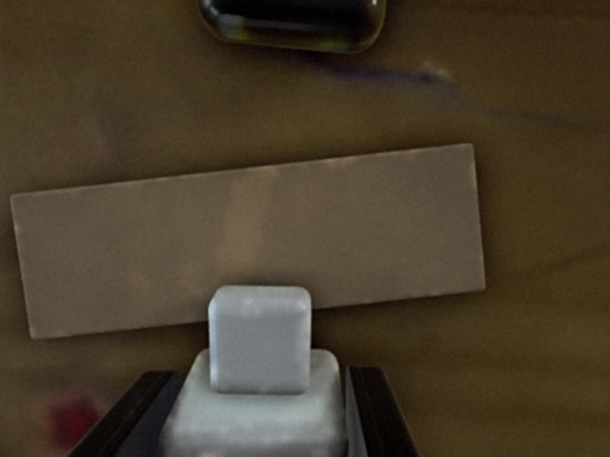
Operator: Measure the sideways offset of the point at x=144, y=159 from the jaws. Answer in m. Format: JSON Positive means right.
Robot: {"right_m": -0.024}
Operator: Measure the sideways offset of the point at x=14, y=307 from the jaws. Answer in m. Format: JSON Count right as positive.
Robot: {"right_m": -0.050}
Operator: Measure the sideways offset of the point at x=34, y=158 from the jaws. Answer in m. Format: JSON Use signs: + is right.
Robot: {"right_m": -0.045}
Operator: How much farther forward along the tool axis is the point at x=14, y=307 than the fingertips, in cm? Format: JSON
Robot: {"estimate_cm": 1.0}
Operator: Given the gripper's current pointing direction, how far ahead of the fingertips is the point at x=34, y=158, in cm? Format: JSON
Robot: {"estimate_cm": 1.0}
